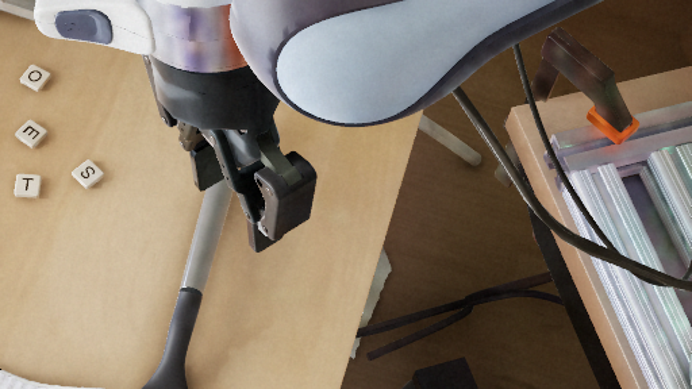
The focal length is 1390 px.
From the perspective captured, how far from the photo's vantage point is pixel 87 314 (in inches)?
41.09

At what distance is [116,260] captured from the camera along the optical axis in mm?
1068

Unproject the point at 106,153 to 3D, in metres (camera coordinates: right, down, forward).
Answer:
(-0.192, -0.033, 1.112)

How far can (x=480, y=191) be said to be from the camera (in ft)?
6.565

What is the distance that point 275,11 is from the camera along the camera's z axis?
55.2 centimetres

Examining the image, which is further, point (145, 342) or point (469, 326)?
point (469, 326)

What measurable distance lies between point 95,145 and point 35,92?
2.74 inches

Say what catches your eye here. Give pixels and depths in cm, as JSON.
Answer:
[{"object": "silver rod", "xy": [184, 311], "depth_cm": 102.1}]

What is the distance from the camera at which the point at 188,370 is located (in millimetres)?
1031

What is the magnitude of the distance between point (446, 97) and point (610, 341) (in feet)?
3.264

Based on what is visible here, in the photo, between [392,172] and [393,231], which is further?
[393,231]

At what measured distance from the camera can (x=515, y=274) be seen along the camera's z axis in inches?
76.46

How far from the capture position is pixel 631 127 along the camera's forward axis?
1144 millimetres

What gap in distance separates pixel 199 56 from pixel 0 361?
0.420 metres

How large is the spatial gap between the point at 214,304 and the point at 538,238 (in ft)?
1.068

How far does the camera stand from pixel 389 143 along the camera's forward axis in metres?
1.147

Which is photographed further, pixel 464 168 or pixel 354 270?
pixel 464 168

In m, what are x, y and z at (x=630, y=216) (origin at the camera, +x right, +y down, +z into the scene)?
(0.228, 0.018, 1.115)
